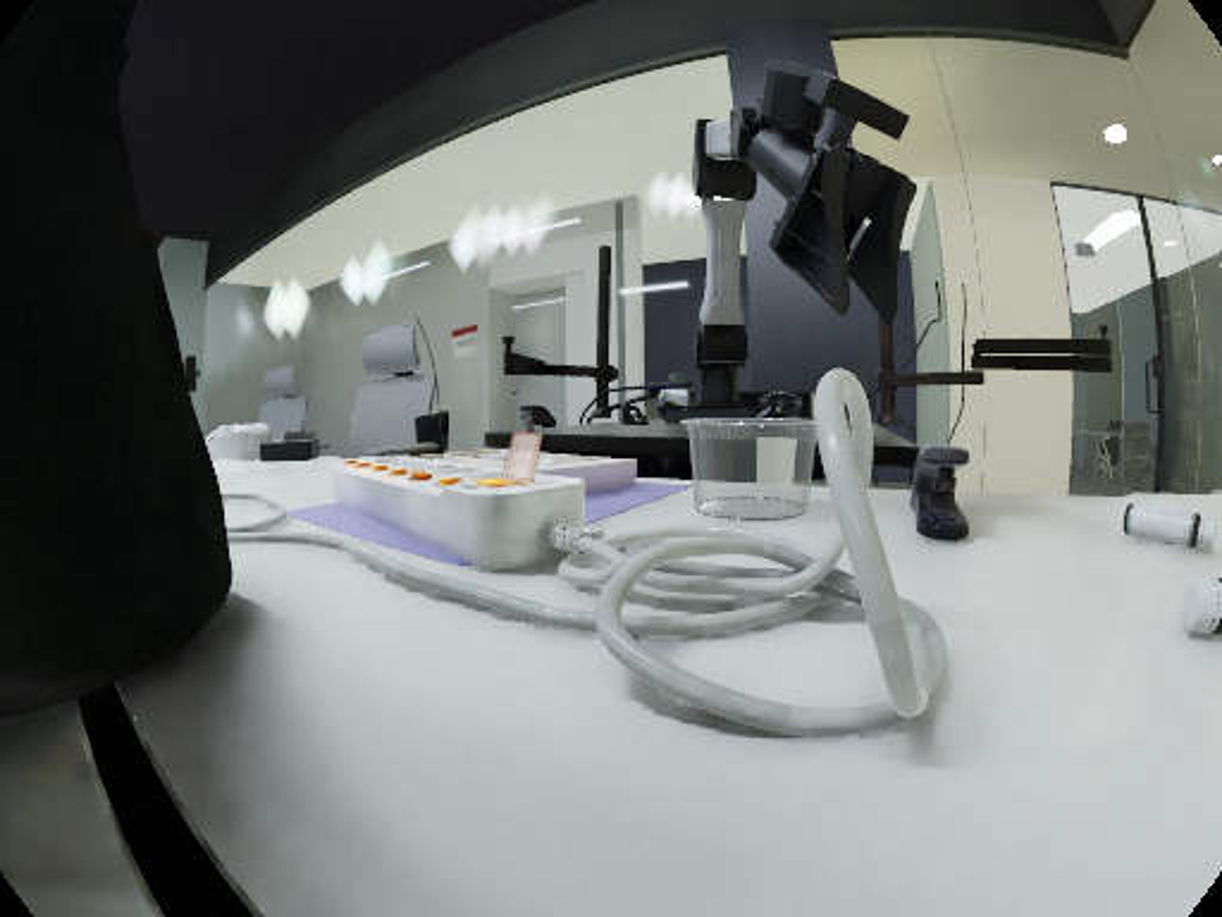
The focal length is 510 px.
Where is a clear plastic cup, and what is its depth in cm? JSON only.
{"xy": [757, 485], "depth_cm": 35.7}
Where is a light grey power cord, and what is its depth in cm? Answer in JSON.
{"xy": [915, 684], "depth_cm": 8.9}
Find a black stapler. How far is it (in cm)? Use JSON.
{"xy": [939, 481], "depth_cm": 28.9}
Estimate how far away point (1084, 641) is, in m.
0.124
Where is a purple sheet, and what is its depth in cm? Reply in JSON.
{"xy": [411, 545], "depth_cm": 30.0}
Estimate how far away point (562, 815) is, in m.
0.089
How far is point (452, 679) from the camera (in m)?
0.146
